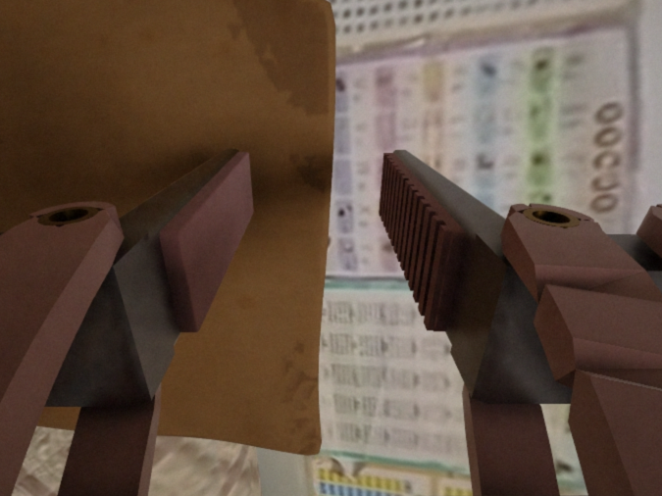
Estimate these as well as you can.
Need to know if point (x=556, y=467) is further from the camera than point (x=267, y=160). Yes.
What's the 3D distance point (x=87, y=367) to point (x=313, y=346)? 12.1 centimetres.
point (x=313, y=346) or point (x=87, y=367) nearer to camera Point (x=87, y=367).
Straight-line distance, point (x=556, y=467) to point (x=254, y=122)? 76.9 centimetres.
Point (x=332, y=379) vs point (x=254, y=122): is the first one farther from the camera? Yes.
Is point (x=351, y=216) more than 20 centimetres from where the picture was taken? Yes.
Measure point (x=332, y=379) to point (x=267, y=160), straight line. 61.1 centimetres.
